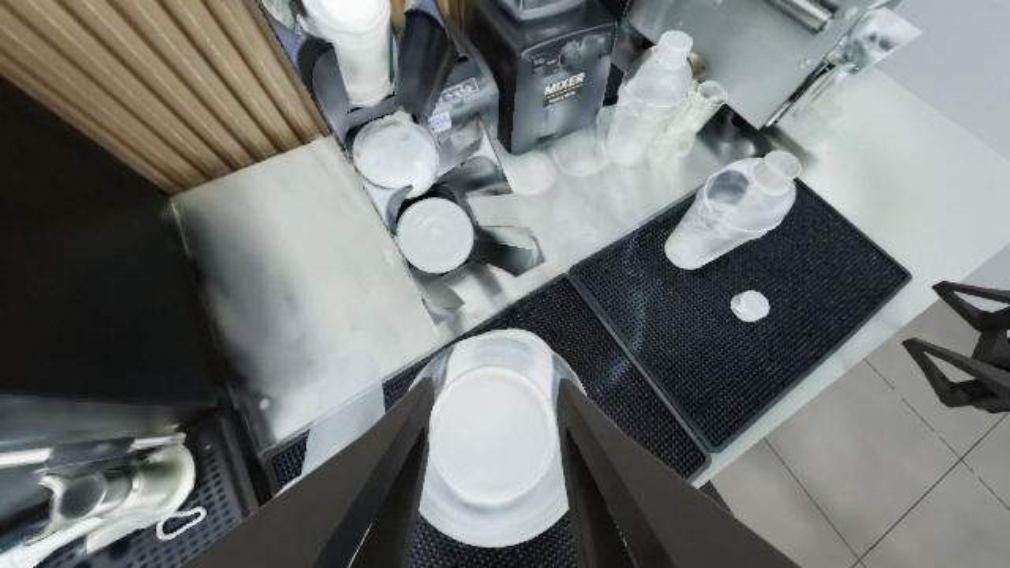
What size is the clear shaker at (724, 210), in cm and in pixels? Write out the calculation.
Real size ≈ 18.0 cm
Opposite edges: (666, 240), (799, 173)
Size in pixels = √((799 - 666)² + (240 - 173)²) = 149 px
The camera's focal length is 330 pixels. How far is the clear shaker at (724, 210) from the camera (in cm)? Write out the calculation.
Depth = focal length · real size / size in pixels = 330 · 18.0 / 149 = 39.9 cm
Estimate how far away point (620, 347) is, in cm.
45.8
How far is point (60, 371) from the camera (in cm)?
25.1
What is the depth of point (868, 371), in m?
1.373
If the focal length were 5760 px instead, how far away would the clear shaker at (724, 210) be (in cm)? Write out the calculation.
Depth = focal length · real size / size in pixels = 5760 · 18.0 / 149 = 695.8 cm
